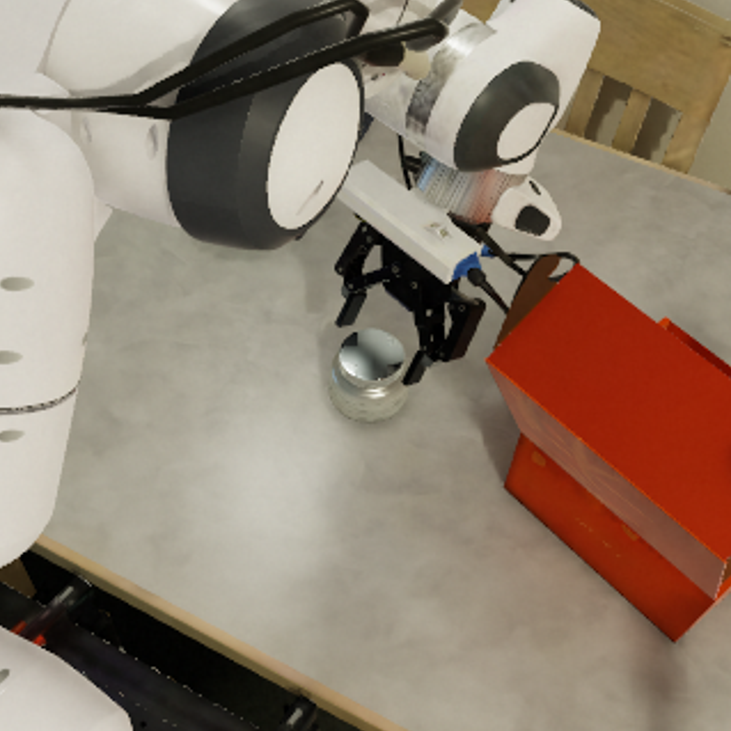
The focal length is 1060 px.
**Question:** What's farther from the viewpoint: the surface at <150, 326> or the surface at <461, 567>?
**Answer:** surface at <150, 326>

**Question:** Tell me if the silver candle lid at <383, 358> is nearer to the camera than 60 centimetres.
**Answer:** nope

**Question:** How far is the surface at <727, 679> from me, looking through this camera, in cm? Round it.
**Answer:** 93

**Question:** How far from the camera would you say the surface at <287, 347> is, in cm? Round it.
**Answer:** 112

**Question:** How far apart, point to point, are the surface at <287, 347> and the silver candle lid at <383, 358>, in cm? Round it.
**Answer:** 13

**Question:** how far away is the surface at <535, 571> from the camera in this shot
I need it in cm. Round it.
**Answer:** 98

